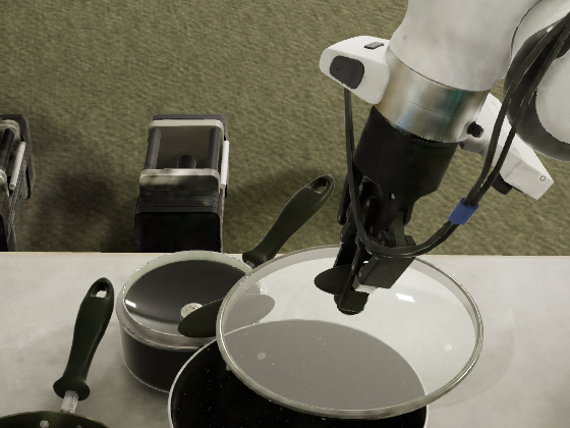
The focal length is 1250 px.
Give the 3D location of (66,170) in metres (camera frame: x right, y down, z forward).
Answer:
(-0.428, -0.085, 2.444)

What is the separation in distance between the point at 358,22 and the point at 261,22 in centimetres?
23.4

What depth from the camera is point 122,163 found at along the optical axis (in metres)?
2.465

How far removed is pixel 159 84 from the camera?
273.9cm

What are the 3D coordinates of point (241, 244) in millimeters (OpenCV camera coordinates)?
(-78, 54, 2237)

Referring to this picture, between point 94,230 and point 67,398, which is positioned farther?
point 94,230

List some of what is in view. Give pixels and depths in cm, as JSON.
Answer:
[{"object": "large clear glass lid", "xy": [327, 343], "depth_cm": 105.2}, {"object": "small black saucepan", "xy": [299, 212], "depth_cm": 134.3}]

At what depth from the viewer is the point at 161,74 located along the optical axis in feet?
9.101

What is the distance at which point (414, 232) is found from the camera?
2265 millimetres

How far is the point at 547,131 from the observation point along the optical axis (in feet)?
2.758

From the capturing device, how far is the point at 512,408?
123.0 cm

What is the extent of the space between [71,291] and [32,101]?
1.364m

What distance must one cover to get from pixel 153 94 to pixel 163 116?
15.53 inches

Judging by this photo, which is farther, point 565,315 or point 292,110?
point 292,110

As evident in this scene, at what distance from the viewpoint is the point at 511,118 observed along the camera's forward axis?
2.834 feet

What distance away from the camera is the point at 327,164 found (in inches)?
96.84

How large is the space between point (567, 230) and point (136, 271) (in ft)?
3.903

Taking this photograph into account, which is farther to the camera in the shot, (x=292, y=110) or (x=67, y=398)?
(x=292, y=110)
